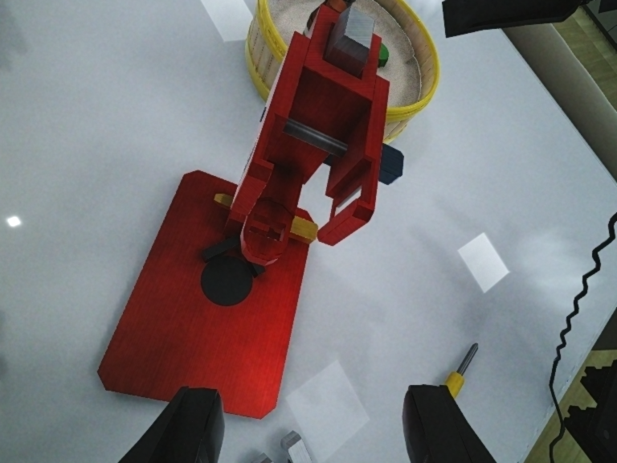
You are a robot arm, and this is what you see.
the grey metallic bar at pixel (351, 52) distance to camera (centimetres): 12
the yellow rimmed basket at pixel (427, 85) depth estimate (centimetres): 38
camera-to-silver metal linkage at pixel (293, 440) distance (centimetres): 23
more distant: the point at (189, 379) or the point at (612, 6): point at (189, 379)
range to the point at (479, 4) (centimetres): 19
